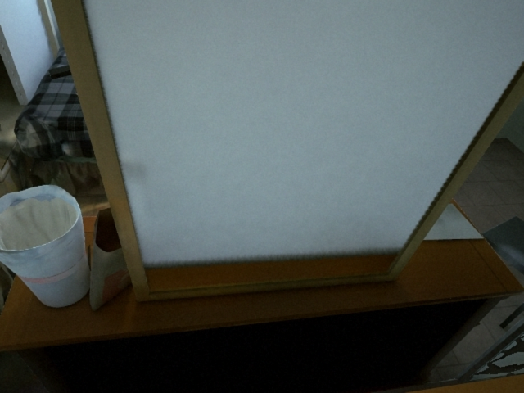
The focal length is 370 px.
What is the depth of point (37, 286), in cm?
104.3
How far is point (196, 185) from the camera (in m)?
0.858
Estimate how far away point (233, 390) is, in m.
1.619
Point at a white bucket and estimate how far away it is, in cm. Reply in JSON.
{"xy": [51, 231], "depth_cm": 114.7}
